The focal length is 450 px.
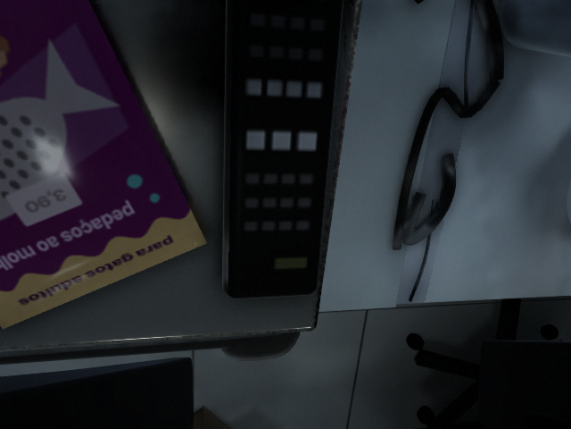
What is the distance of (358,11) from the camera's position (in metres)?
0.186

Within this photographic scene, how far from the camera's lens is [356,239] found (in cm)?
36.2

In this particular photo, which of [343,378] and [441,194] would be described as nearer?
[441,194]

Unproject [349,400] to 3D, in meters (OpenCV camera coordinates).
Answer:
(0.232, 0.678, 1.638)

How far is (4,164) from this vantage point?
0.166 meters

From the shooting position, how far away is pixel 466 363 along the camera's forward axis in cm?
153.4

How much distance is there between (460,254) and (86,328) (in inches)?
11.98

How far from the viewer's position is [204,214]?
0.670ft

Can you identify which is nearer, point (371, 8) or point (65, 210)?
point (65, 210)

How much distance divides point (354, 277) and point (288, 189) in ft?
0.666

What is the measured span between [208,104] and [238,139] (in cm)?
2.2

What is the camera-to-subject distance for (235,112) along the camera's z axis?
175mm

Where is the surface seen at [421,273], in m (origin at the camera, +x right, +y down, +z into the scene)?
(0.116, 0.051, 0.384)

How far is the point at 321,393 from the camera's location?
1.597 m

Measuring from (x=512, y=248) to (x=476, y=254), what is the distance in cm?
3.5

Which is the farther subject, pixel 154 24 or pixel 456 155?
pixel 456 155

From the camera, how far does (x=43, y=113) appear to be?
163 millimetres
